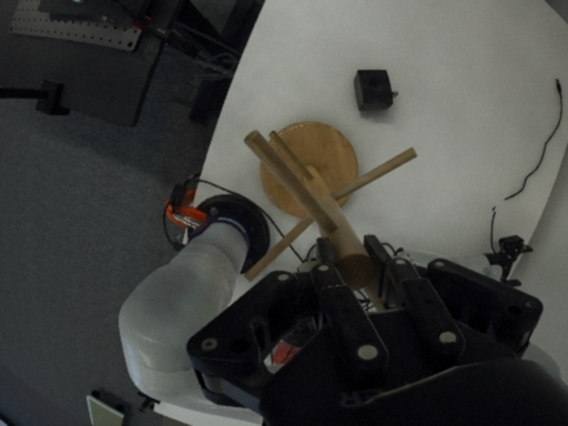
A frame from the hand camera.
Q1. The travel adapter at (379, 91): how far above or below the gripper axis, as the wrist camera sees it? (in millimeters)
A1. Approximately 135mm up.

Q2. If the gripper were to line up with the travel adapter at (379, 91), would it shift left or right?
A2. The answer is right.

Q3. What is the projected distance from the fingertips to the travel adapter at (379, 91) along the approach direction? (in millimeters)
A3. About 288mm along the axis.

